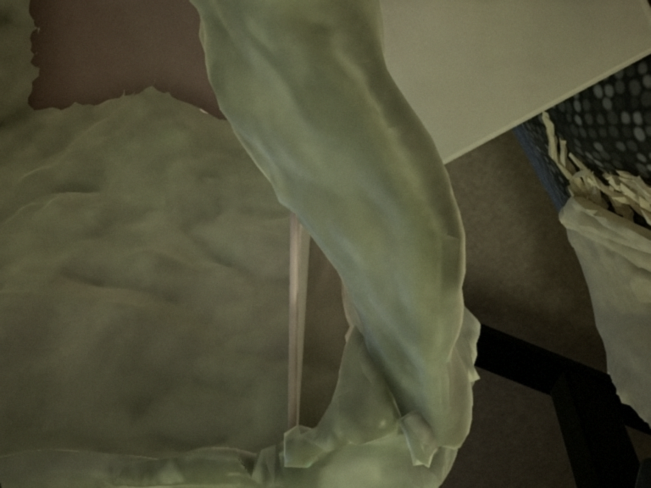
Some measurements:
Operator: Is the white fringed cloth at column 626, row 323 less than 0.3 meters away from where the picture was taken? Format: JSON
Robot: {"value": false}
Operator: Is the point at column 464, row 329 less than 0.09 meters away from where the picture was taken? Format: JSON
Robot: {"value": false}
Operator: Is the point at column 509, row 146 less than 0.6 meters away from where the picture was taken? Format: JSON
Robot: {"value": false}
